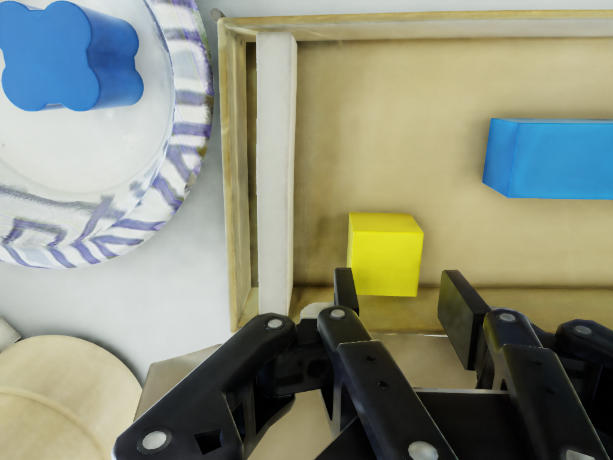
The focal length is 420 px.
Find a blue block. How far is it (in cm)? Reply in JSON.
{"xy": [65, 67], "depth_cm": 14.5}
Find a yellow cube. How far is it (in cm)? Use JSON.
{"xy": [393, 260], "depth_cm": 17.6}
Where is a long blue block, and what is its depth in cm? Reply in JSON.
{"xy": [580, 147], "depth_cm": 15.8}
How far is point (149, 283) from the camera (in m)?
0.22
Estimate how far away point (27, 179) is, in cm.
19.9
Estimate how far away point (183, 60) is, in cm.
14.7
